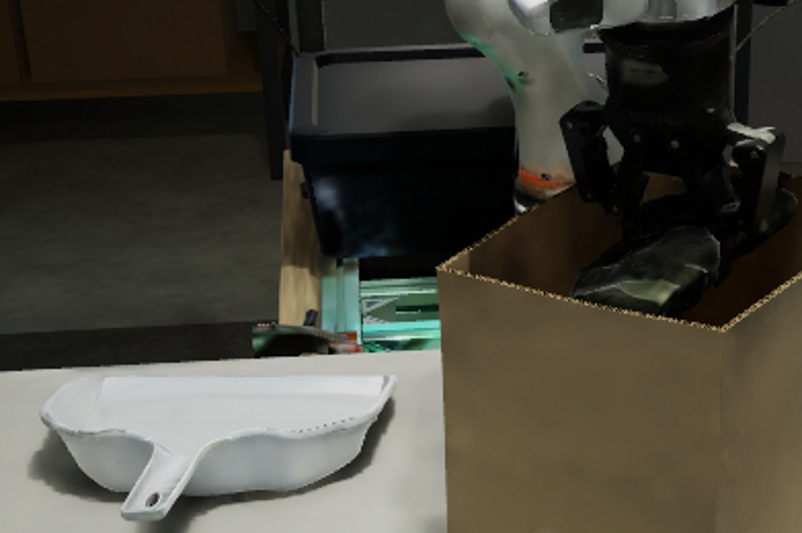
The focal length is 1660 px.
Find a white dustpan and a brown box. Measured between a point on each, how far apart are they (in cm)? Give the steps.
White dustpan: pixel (253, 417), depth ≈ 127.5 cm
Brown box: pixel (614, 470), depth ≈ 96.3 cm
Offset in the image plane ≈ 26.8 cm
Depth offset = 127.5 - 96.3 = 31.2 cm
Straight-line distance = √(offset in the image plane² + depth offset²) = √(26.8² + 31.2²) = 41.1 cm
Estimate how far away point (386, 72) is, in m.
2.04
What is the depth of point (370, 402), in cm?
128.2
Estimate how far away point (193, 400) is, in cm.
128.8
